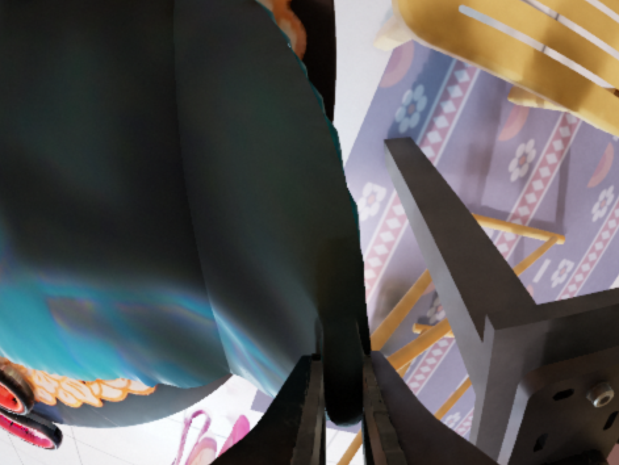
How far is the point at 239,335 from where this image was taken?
0.502ft

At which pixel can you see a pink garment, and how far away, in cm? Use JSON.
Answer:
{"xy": [195, 461], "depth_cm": 39.3}

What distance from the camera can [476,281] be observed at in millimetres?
313

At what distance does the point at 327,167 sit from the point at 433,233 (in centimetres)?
33.4

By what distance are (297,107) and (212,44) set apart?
0.117 feet

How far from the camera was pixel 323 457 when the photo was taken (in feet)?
0.264

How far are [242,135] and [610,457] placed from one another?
5.445 ft

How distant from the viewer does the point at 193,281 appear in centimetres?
15.3

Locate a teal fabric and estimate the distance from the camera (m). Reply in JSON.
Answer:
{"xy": [167, 142], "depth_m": 0.127}

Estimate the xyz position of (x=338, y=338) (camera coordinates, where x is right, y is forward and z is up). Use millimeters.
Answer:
(6, 85, -23)

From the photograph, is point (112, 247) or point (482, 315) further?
point (482, 315)

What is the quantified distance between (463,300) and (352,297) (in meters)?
0.235

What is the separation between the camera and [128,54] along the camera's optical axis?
11.4 cm

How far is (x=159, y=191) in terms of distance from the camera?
0.443ft

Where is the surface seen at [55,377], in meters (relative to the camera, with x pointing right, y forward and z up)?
(-0.157, 0.203, -0.088)

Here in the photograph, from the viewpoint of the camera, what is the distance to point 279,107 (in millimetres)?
94

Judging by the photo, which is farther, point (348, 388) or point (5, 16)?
point (5, 16)

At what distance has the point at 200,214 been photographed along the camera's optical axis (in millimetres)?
134

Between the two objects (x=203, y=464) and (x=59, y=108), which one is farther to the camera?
(x=203, y=464)
